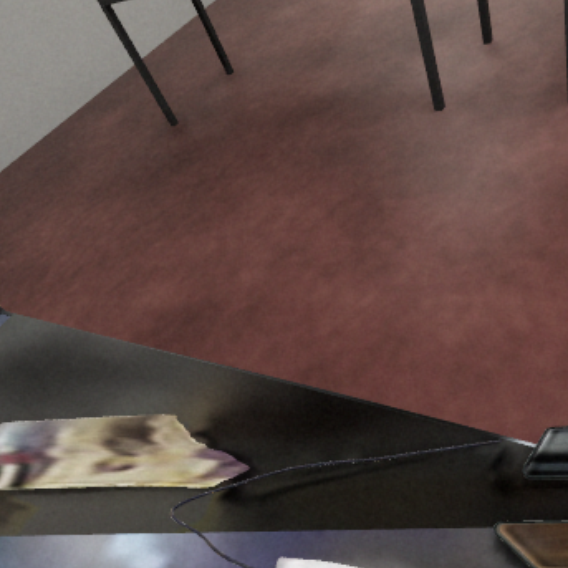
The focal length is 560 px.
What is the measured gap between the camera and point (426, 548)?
50.7 cm

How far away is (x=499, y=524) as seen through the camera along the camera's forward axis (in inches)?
18.94

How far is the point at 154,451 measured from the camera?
0.762 meters

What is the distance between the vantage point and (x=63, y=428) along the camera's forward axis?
885 millimetres

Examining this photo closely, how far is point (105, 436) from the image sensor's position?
2.729 feet

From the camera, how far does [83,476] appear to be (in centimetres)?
77.9

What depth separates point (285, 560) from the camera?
534 millimetres

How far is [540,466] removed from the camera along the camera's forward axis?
510 mm
